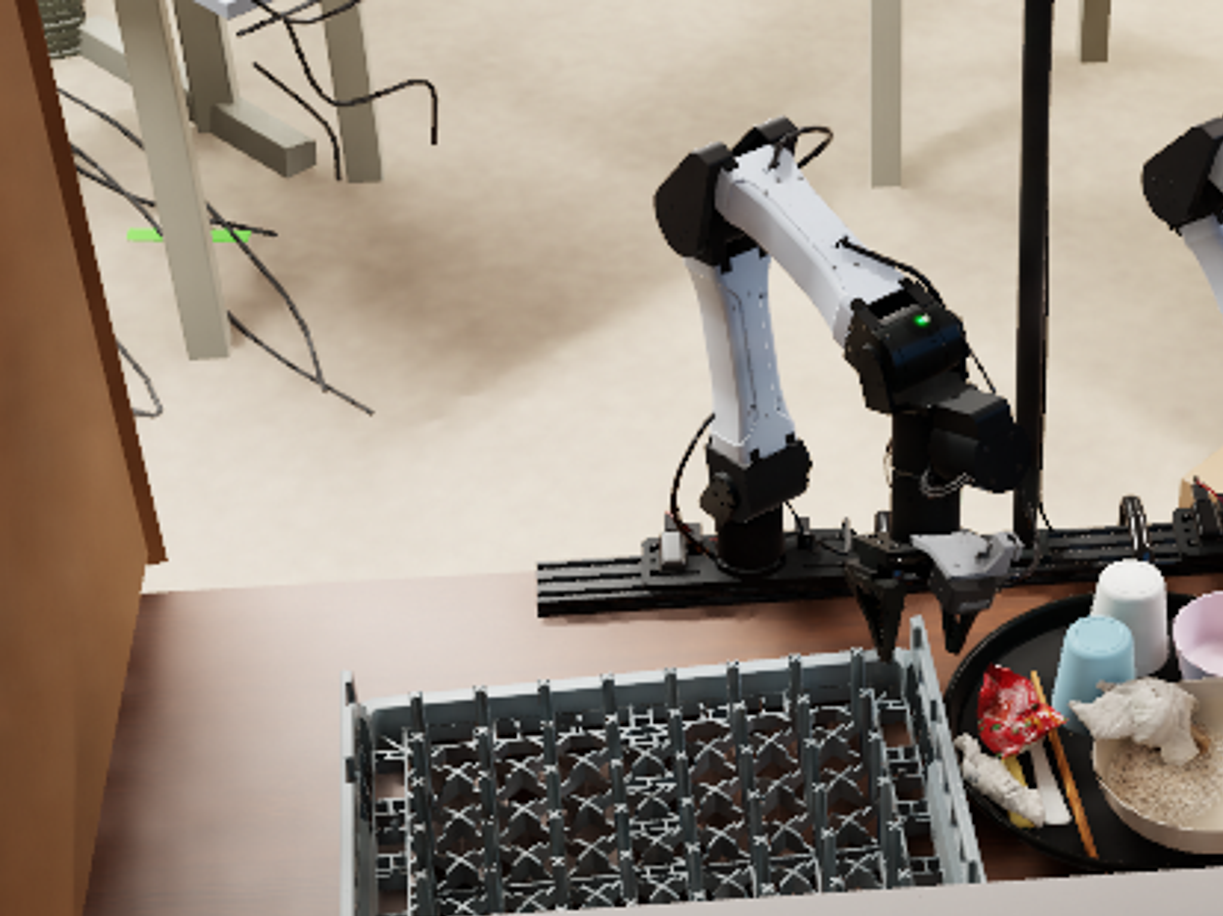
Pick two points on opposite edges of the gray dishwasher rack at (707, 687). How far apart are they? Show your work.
True span ≈ 50.4 cm
Edge pixels: (339, 790), (953, 749)
Apparent span = √((953 − 339)² + (790 − 749)²) = 615 px
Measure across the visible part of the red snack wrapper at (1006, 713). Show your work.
True span ≈ 6.3 cm
Edge pixels: (981, 737), (1033, 689)
Apparent span = √((1033 − 981)² + (737 − 689)²) = 71 px
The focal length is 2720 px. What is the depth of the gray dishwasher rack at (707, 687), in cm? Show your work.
Depth = focal length × true span ÷ apparent span = 2720 × 50.4 ÷ 615 = 222.9 cm
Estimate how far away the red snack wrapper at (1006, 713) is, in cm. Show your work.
Depth = focal length × true span ÷ apparent span = 2720 × 6.3 ÷ 71 = 241.4 cm
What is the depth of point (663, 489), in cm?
383.4
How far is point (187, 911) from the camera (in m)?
2.21
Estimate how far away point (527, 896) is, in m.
2.22
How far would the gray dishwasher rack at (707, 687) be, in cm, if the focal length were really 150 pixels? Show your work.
Depth = focal length × true span ÷ apparent span = 150 × 50.4 ÷ 615 = 12.3 cm
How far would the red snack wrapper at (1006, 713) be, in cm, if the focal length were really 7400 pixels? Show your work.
Depth = focal length × true span ÷ apparent span = 7400 × 6.3 ÷ 71 = 656.6 cm
